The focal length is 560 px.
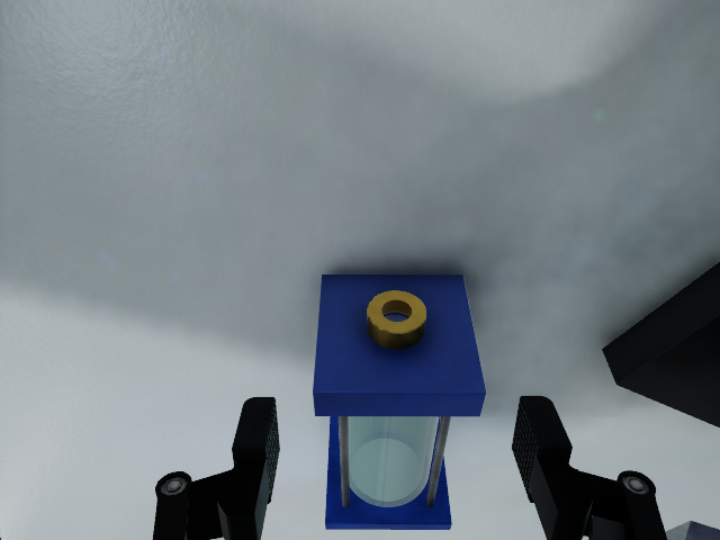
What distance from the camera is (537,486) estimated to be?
130 mm

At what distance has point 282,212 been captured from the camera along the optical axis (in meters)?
0.164

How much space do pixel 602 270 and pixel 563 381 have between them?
0.060 m

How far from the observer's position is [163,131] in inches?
5.78

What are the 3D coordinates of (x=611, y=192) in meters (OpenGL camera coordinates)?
(0.072, 0.022, -0.160)

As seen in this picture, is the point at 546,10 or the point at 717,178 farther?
the point at 717,178

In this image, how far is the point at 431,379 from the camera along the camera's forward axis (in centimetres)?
15.0

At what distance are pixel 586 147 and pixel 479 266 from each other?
0.048 m

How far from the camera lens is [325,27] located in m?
0.129

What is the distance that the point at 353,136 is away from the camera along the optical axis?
148 millimetres

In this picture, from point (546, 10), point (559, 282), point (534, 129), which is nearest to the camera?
point (546, 10)

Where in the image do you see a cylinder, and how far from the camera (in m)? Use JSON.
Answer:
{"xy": [381, 377], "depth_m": 0.150}

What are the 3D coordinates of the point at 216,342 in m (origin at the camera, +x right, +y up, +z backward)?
(-0.053, -0.027, -0.205)

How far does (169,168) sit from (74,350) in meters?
0.096

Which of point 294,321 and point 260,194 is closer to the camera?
point 260,194

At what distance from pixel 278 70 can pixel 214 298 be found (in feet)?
0.278

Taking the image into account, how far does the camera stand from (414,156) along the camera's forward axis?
0.498 ft

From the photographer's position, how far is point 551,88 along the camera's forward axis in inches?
5.46
